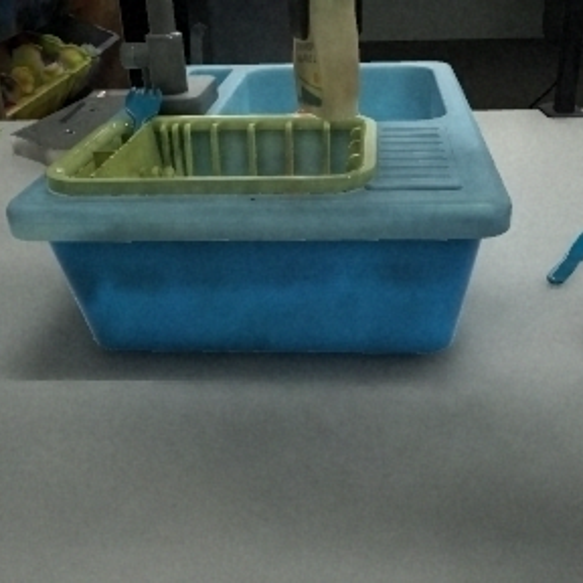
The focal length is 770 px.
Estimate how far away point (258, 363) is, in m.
0.45
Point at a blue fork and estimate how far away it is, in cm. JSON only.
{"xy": [140, 114], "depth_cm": 51.9}
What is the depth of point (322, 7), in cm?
41.1
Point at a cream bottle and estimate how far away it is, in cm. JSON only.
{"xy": [335, 37], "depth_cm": 41.5}
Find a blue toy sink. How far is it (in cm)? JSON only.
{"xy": [440, 169], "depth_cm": 43.0}
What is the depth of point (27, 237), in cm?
40.0
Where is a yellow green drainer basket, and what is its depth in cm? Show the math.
Position in the image: (114, 171)
Opposite edges: (61, 156), (376, 153)
Span in the image = sqrt((376 - 61)^2 + (156 - 153)^2) = 315 px
True span: about 18.2 cm
Depth = focal length * true span / span in the image = 770 * 18.2 / 315 = 44.5 cm
